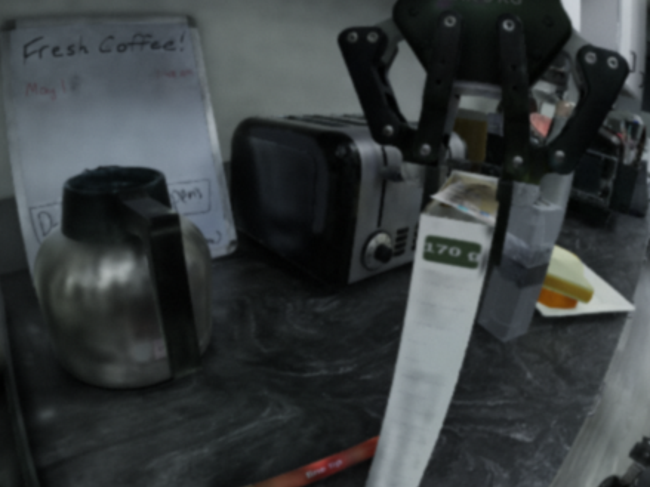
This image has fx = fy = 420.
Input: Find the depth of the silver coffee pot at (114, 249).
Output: 28.7 cm
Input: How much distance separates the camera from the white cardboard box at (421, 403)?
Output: 17.3 cm
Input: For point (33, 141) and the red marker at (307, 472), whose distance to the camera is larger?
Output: point (33, 141)
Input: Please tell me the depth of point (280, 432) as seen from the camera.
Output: 30.1 cm
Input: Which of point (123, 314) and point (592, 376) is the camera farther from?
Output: point (592, 376)
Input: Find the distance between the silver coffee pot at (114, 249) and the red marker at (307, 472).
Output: 21.2 cm
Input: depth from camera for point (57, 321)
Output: 28.3 cm
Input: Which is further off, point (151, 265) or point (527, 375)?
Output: point (527, 375)
